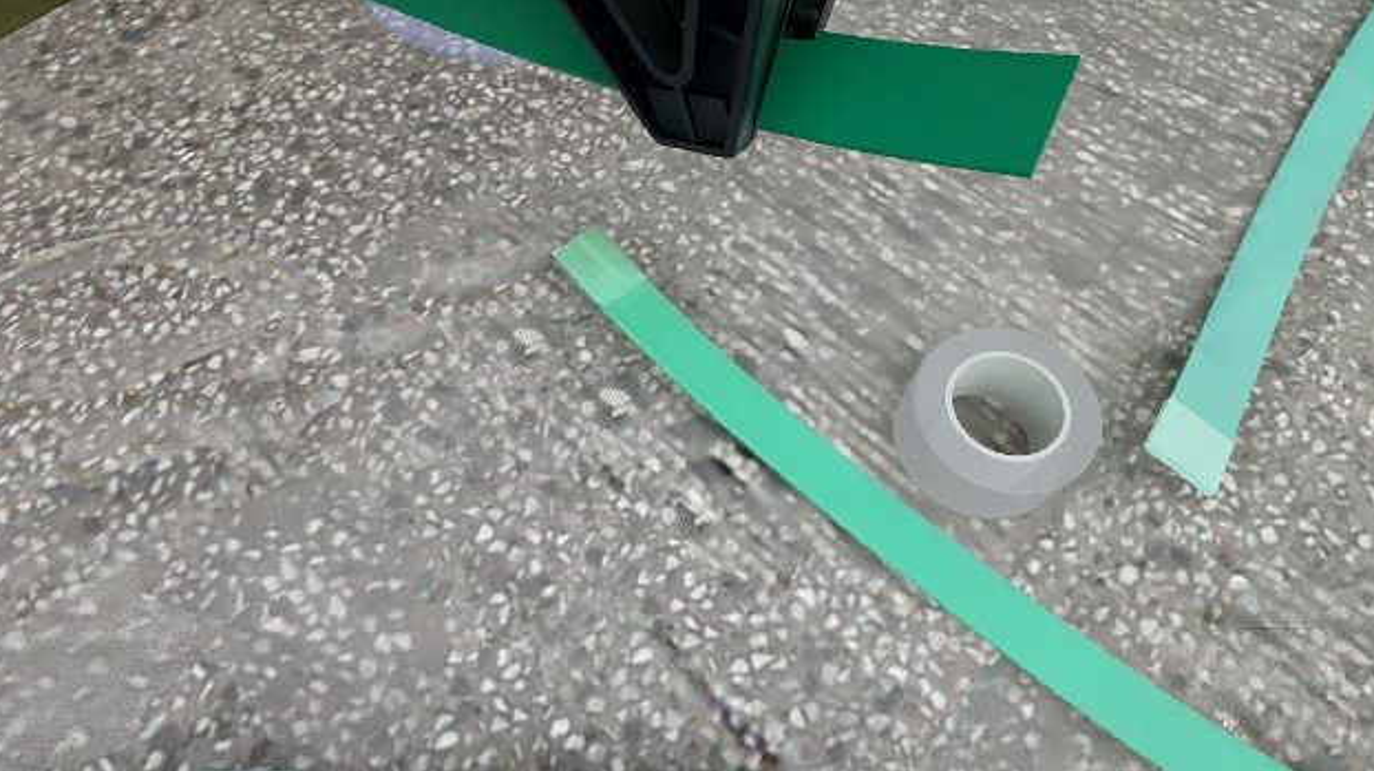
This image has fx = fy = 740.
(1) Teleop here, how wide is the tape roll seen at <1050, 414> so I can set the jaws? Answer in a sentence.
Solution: The physical width of the tape roll seen at <1050, 414> comes out to 40 mm.
